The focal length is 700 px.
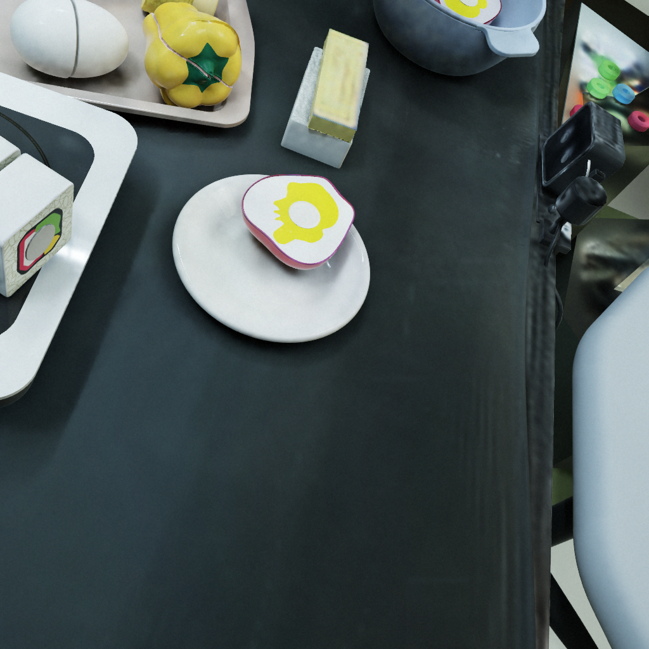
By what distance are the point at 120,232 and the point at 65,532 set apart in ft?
0.47

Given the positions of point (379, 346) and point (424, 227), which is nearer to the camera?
point (379, 346)

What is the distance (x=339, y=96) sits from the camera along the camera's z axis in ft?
1.28

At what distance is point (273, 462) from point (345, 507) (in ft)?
0.12

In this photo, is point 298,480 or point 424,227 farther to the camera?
point 424,227

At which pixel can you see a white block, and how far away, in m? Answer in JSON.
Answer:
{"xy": [296, 123], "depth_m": 0.384}

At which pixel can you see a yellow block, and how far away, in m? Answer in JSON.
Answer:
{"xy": [333, 76], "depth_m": 0.397}

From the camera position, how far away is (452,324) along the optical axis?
0.38 meters

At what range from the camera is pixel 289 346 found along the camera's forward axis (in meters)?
0.34

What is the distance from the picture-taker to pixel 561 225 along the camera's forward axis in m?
0.42

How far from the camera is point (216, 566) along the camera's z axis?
274 millimetres

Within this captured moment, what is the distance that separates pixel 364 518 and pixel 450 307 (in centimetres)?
13.2

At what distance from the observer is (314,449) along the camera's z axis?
1.024 ft

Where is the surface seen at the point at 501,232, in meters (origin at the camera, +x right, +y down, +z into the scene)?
(0.108, -0.056, 0.425)

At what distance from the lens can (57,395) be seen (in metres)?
0.29

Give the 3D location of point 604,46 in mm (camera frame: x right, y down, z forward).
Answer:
(437, -434, 1088)

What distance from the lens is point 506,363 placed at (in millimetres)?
374

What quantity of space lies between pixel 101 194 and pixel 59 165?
2.2cm

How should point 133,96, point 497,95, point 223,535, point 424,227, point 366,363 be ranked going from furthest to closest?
point 497,95, point 424,227, point 133,96, point 366,363, point 223,535
